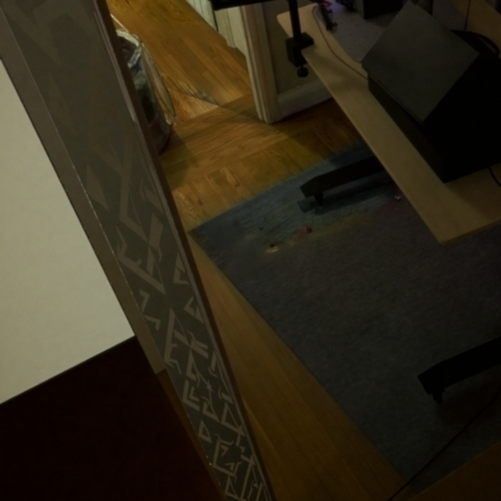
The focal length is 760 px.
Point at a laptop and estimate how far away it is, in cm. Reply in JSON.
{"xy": [445, 85], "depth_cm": 201.9}
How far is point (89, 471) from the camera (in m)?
2.510
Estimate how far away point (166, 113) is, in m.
3.755
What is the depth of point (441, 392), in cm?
250.9
